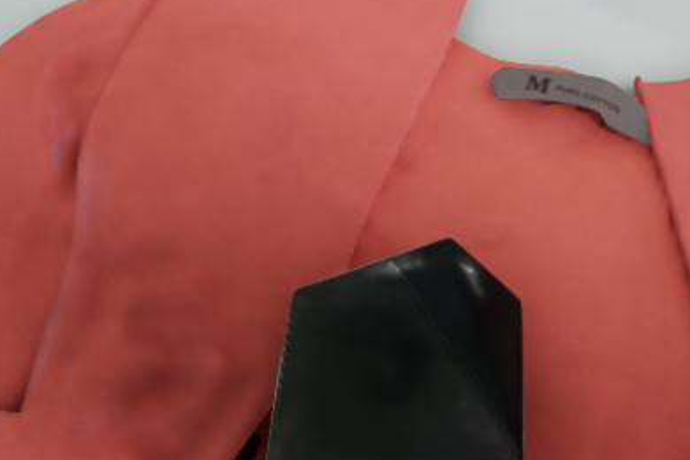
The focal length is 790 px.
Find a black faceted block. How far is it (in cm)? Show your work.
Position in the image: (418, 348)
Opposite edges: (275, 401), (524, 401)
Size in pixels = 524 - 275 = 249 px
Physical size ≈ 5.8 cm
Distance from the camera = focal length · physical size / size in pixels = 790 · 5.8 / 249 = 18.4 cm
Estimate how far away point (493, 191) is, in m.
0.257
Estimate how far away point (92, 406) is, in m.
0.202
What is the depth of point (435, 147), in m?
0.267
